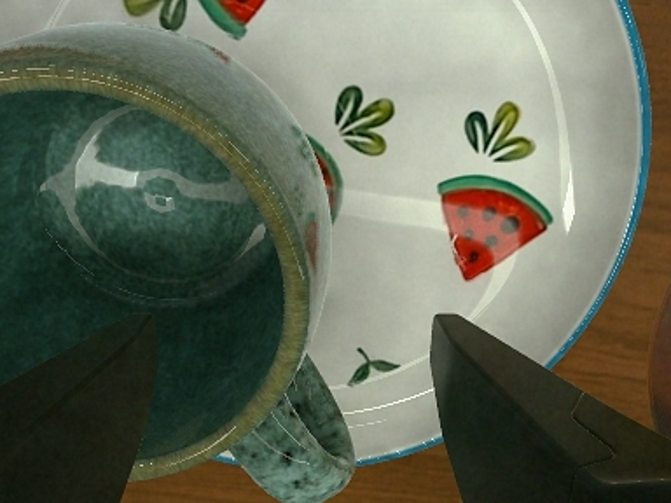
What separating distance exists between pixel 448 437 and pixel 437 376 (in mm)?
11

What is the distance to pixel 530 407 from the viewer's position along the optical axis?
7.8 cm

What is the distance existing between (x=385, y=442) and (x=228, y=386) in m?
0.08

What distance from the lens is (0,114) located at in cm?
16.1

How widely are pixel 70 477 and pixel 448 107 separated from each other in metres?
0.15

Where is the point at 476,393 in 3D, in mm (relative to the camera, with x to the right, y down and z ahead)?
(20, 20, 91)

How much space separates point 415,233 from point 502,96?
49 mm

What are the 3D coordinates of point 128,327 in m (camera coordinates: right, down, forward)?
(-0.034, 0.012, 0.104)

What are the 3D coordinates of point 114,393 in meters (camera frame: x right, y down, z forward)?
(-0.032, 0.021, 0.093)

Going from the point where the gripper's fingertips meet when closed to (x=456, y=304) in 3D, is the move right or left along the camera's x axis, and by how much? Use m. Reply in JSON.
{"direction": "right", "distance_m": 0.048}

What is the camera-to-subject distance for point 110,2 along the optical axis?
0.18 meters

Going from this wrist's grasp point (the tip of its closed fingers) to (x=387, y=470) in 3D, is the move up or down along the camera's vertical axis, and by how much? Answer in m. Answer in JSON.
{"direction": "down", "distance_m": 0.085}

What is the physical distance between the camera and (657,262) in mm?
266

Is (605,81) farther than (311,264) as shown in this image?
Yes

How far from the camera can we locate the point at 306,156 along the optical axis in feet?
0.47

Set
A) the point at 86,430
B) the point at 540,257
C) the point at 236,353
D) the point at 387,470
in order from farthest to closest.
1. the point at 387,470
2. the point at 540,257
3. the point at 236,353
4. the point at 86,430

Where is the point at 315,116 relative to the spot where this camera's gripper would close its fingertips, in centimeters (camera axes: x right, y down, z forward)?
(0.1, -5.7, 7.7)

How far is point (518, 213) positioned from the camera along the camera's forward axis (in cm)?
20.5

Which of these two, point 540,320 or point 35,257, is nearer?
point 35,257

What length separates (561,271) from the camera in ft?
0.68

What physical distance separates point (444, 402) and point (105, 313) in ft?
0.42

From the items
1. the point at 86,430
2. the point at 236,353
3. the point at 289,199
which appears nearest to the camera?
the point at 86,430

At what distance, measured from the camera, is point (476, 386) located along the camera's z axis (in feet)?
0.30

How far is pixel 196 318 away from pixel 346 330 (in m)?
0.05

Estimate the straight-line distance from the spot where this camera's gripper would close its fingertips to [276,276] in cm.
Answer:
7.6

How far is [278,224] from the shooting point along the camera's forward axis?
12.2 centimetres
